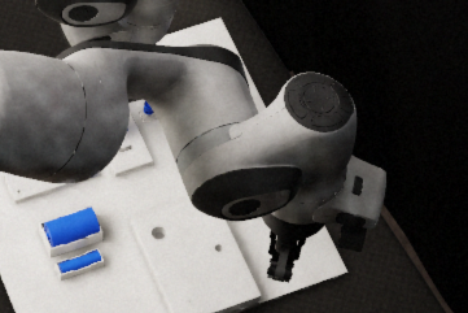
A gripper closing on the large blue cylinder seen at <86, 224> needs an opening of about 0.03 meters.
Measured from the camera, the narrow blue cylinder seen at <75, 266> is 2.34 meters away.
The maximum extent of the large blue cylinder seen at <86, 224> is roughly 0.06 meters.
